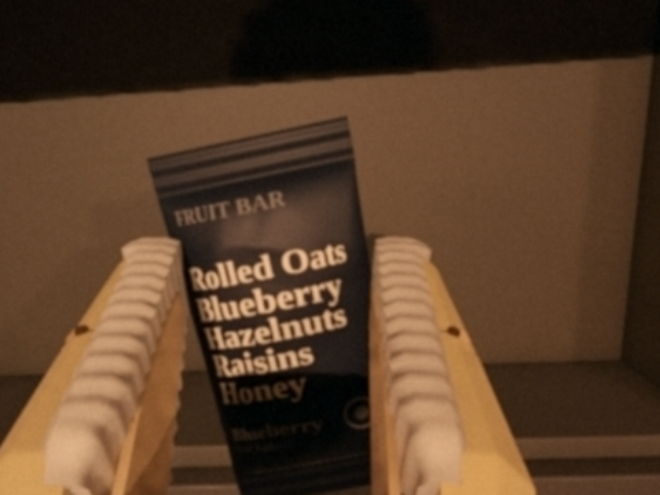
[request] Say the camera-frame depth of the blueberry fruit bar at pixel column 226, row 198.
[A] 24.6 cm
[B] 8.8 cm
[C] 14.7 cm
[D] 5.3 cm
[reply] [C] 14.7 cm
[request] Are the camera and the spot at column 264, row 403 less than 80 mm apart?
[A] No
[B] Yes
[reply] [A] No
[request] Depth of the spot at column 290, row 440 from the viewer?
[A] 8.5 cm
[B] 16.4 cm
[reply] [B] 16.4 cm
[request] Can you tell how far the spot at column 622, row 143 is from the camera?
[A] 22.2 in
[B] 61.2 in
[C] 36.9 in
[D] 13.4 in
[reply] [D] 13.4 in
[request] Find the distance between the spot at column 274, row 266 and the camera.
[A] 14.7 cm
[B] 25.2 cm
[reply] [A] 14.7 cm
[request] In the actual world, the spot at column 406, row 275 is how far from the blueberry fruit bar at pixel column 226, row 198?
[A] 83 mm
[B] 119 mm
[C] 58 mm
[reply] [C] 58 mm
